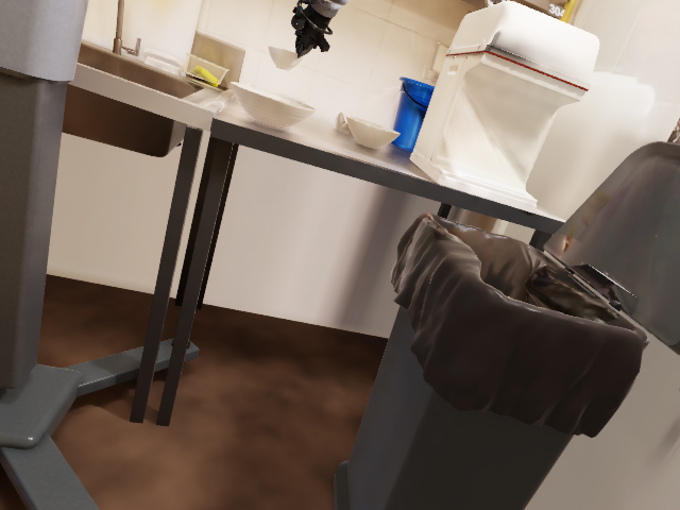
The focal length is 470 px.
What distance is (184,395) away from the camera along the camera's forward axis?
1496 mm

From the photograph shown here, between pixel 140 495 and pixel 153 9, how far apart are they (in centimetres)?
145.4

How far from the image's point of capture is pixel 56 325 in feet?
5.36

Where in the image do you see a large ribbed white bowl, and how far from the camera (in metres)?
(256, 108), 1.093 metres

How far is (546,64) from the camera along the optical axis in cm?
107.4

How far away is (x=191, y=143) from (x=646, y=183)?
1.05 meters

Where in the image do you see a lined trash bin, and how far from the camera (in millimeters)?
(485, 332), 727 millimeters

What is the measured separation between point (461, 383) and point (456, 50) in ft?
3.09

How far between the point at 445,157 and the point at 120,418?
1.15m

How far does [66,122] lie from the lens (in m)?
1.10

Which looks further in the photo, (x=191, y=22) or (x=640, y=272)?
(x=191, y=22)

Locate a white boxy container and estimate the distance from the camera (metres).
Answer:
[498,128], 1.228 metres

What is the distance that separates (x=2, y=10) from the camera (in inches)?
31.07

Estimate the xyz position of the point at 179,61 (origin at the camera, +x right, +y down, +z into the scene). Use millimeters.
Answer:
(-539, -652, 1611)

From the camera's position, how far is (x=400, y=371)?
1059mm

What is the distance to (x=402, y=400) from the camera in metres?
1.00

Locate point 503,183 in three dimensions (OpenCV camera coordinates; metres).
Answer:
(0.445, -0.195, 1.258)

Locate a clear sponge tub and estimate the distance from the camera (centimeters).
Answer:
(191, 62), 152.7 centimeters

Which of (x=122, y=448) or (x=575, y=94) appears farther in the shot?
(x=122, y=448)

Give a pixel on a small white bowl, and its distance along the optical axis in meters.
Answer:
(285, 55), 1.283 meters

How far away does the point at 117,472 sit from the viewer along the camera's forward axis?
1.19 meters

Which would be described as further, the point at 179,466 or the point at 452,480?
the point at 179,466
